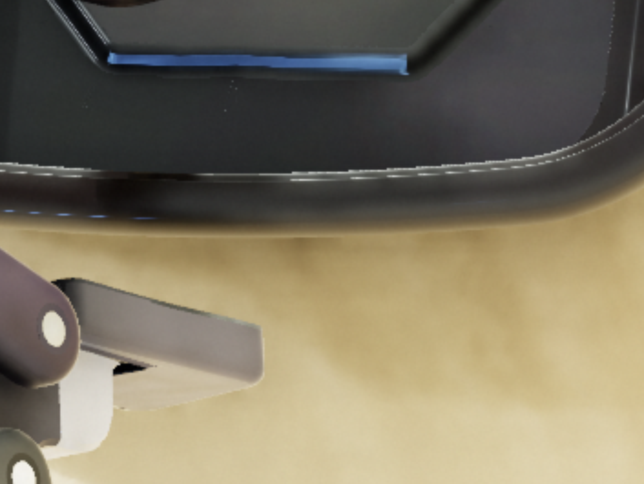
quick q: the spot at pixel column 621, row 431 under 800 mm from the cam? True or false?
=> True.
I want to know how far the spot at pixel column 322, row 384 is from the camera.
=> Maybe 536 mm.
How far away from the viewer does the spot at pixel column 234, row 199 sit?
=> The depth is 499 mm.
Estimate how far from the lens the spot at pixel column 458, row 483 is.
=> Its depth is about 527 mm.
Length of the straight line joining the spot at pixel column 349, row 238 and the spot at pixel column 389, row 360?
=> Roughly 19 mm.
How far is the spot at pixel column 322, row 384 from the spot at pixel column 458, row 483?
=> Around 24 mm.
